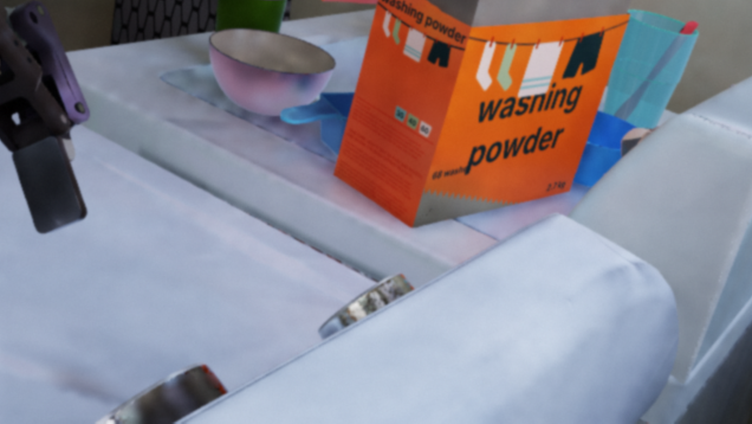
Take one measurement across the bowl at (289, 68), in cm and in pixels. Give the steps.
Real size: about 11.0 cm
Edges: (210, 61), (326, 84)
Size in pixels = sqrt((326 - 210)^2 + (84 - 61)^2) = 118 px
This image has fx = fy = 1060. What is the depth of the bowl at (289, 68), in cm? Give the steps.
Depth = focal length * real size / size in pixels = 1060 * 11.0 / 118 = 98.8 cm
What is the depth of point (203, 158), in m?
0.945
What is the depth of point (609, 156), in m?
1.048
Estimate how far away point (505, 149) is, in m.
0.928
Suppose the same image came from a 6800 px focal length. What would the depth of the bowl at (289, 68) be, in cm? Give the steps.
Depth = focal length * real size / size in pixels = 6800 * 11.0 / 118 = 633.9 cm
